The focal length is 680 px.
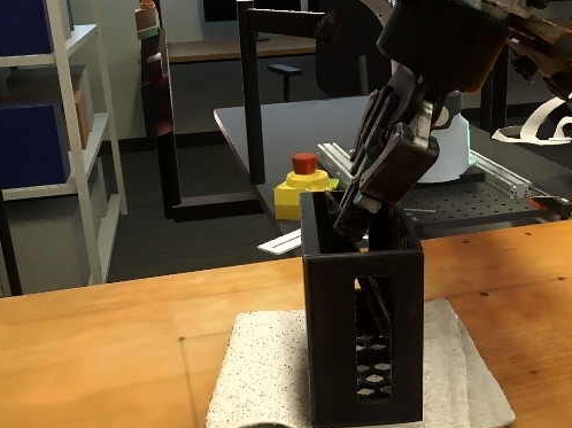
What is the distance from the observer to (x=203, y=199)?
1.30m

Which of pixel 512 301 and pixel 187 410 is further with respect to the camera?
pixel 512 301

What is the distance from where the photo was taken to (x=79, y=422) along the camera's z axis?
1.724 ft

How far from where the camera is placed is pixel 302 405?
0.51m

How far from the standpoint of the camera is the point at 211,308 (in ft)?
2.24

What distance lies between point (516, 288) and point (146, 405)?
0.38 m

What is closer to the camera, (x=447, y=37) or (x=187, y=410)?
(x=447, y=37)

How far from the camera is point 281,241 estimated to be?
99.7cm

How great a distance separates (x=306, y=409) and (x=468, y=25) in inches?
11.57

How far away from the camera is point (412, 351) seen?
18.18 inches

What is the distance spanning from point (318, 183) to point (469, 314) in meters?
0.48

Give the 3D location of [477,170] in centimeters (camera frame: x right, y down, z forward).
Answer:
(32.1, -7.3, 112.7)

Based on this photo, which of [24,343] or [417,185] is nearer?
[24,343]

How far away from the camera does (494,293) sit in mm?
675

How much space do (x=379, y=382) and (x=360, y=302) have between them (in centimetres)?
9.0

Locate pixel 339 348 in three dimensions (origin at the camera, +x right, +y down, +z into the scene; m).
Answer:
(0.036, 0.090, 0.460)

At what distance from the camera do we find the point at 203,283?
734 mm
